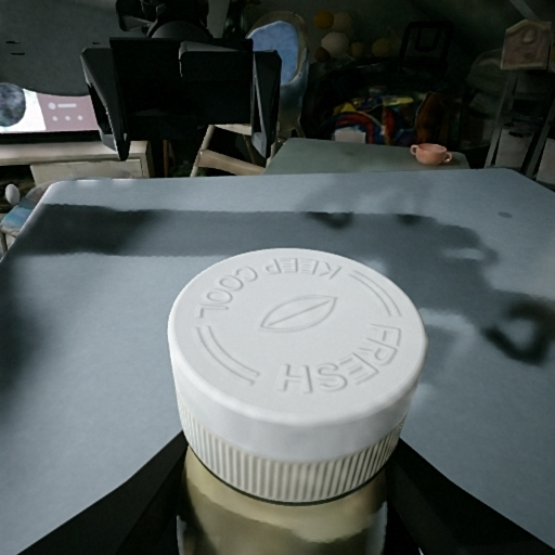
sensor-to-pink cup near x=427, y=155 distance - 152.4 cm
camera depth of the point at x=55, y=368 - 32.3 cm
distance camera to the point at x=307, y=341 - 6.0 cm
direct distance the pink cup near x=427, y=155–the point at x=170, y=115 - 140.2 cm
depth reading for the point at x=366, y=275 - 7.5 cm
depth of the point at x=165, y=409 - 29.5 cm
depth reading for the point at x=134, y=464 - 26.0 cm
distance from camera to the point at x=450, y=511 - 6.3 cm
